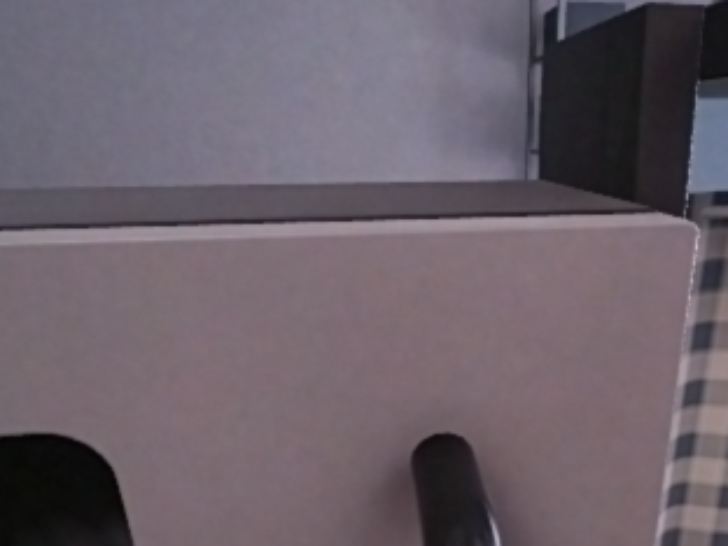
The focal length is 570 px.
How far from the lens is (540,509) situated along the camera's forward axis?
0.086 metres

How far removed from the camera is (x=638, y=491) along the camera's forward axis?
0.085m

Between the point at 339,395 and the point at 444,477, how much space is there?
1.9 centimetres

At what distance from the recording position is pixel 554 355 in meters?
0.080

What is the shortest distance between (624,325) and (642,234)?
13 millimetres

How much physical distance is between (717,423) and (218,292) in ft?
0.497

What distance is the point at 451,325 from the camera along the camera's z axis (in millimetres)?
79

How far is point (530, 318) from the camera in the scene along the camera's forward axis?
0.078 meters

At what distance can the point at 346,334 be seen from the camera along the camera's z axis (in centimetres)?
7.9

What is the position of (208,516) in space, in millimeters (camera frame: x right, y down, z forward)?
(-22, 36, 85)

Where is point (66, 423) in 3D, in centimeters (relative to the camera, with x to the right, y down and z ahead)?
(-3.8, 2.0, 8.2)

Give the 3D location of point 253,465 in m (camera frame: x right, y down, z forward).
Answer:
(-0.015, 0.028, 0.083)

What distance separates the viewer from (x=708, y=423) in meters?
0.154

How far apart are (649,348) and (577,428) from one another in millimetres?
16

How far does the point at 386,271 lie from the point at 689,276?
0.044 m

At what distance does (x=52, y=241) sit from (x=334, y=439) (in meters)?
0.042

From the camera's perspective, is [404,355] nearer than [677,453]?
Yes

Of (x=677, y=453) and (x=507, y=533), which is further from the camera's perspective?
(x=677, y=453)

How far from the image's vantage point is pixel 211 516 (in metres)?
0.085

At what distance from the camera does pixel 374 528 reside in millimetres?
86
